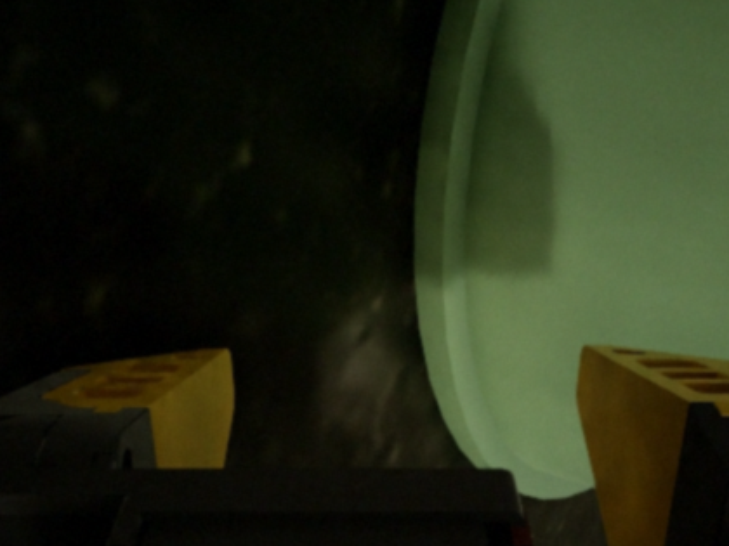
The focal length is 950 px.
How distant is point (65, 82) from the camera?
0.551 feet

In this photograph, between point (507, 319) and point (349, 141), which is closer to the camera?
point (349, 141)

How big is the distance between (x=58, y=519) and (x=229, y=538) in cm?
2.5

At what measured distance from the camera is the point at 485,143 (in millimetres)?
252

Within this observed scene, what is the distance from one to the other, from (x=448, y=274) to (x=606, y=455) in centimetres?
9.1

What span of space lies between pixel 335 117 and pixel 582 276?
77 mm

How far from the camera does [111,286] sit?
0.19 meters

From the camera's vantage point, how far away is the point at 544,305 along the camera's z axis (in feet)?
0.85

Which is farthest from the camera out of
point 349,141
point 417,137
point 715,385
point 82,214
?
point 417,137

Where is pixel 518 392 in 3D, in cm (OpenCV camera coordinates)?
(4.6, 3.6, 28.6)

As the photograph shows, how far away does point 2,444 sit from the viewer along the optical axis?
124mm

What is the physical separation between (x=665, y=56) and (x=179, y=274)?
125 mm

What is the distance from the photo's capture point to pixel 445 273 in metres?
0.26

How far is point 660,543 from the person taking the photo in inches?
6.04

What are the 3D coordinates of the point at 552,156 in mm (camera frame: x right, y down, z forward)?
(48, -30, 243)

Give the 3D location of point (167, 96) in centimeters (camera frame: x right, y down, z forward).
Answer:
(-3.8, -3.4, 18.6)

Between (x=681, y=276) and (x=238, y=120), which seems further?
(x=681, y=276)

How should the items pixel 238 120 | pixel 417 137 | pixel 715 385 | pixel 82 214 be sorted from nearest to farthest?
pixel 715 385 < pixel 82 214 < pixel 238 120 < pixel 417 137

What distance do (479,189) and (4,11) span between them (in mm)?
136

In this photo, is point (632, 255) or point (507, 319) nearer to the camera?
point (632, 255)

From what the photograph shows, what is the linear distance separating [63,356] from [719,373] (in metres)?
0.12

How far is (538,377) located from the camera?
27.5 cm

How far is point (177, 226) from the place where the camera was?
0.20 meters
